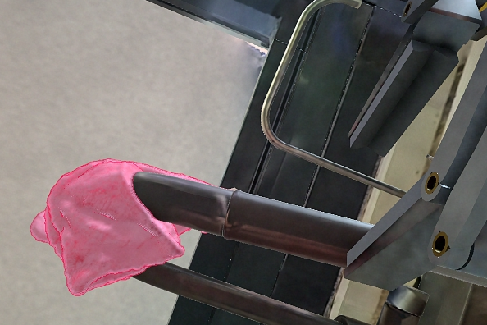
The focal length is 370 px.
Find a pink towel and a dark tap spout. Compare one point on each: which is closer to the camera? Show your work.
Pink towel: at (79, 232), depth ≈ 22.6 cm
Dark tap spout: at (333, 235), depth ≈ 20.0 cm
Depths: 20.0 < 22.6
Closer: dark tap spout
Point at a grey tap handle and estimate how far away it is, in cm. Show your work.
Position in the image: (416, 296)
Opposite edges: (403, 310), (412, 286)
Span in the image = sqrt((412 - 403)^2 + (310 - 286)^2) = 26 px
Real span ≈ 2.7 cm
Depth = focal length * real span / span in the image = 370 * 2.7 / 26 = 38.4 cm
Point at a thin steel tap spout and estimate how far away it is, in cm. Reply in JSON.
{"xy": [307, 155], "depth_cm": 40.5}
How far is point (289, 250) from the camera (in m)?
0.207
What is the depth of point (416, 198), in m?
0.115
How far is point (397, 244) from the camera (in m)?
0.121
